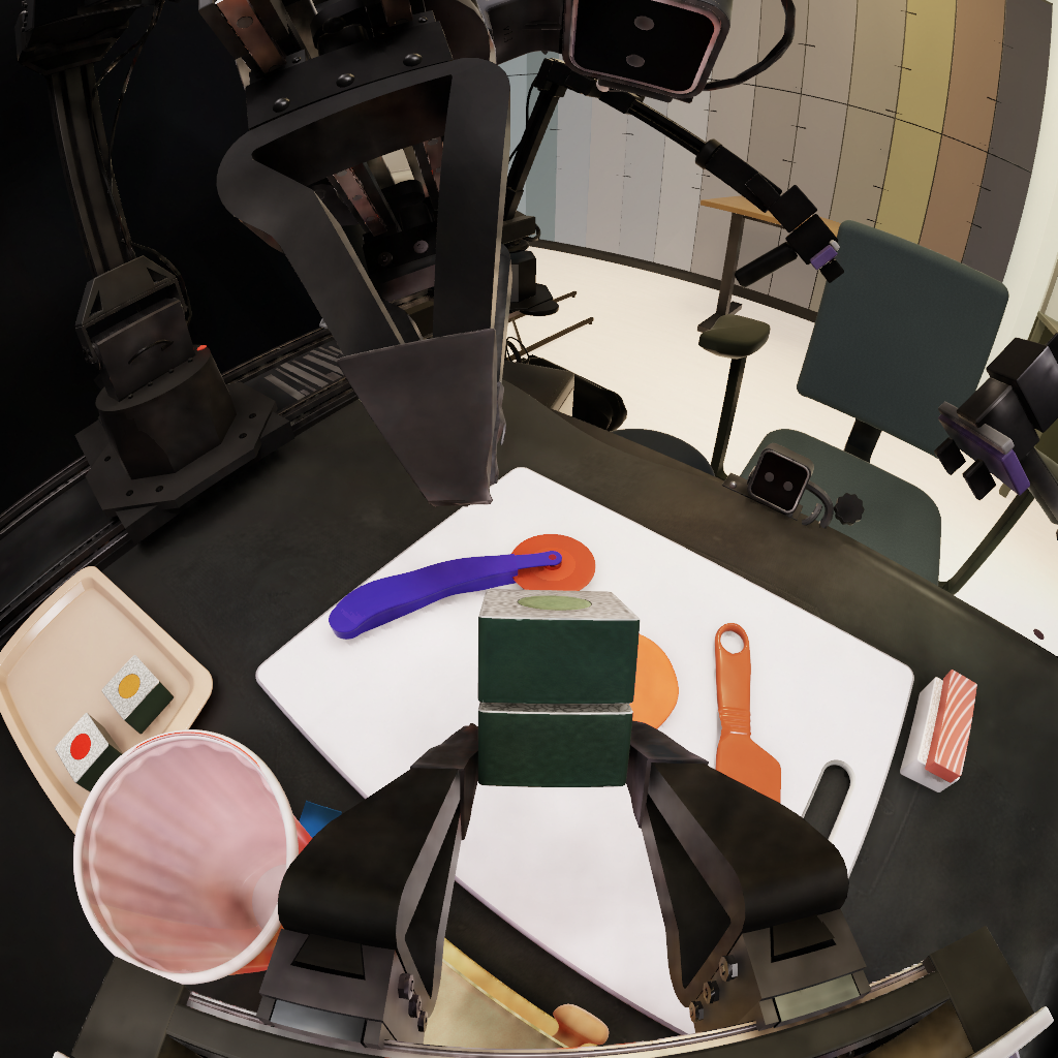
Please report the distance between the lens and the orange knife. -> ~25.4 cm
closer one? the utensil seen at (x=363, y=605) / the green block seen at (x=586, y=636) -> The green block
Between the utensil seen at (x=363, y=605) and the green block seen at (x=586, y=636), how far is it? -> ~24.2 cm
What gripper opening do I need for the green block seen at (x=586, y=636)? -> ~3.6 cm
From this vantage point, how far off is the toy rice block seen at (x=926, y=721)? -> ~24.9 cm
